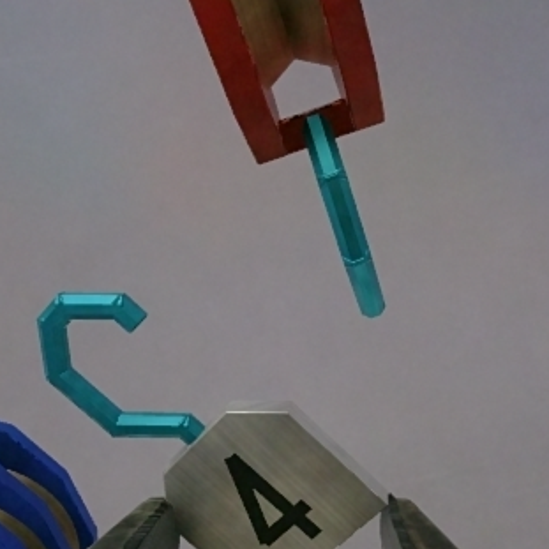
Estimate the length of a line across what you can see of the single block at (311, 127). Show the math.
Real size ≈ 2.1 cm
Edge pixels: (250, 150), (382, 103)
Size in the image = √((382 − 250)² + (150 − 103)²) = 140 px
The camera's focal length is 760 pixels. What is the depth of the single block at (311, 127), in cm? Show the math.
Depth = focal length × real size ÷ size in the image = 760 × 2.1 ÷ 140 = 11.4 cm
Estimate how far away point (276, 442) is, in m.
0.138
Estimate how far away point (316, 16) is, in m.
0.103
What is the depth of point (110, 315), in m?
0.132
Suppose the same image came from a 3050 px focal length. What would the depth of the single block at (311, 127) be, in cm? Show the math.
Depth = focal length × real size ÷ size in the image = 3050 × 2.1 ÷ 140 = 45.8 cm
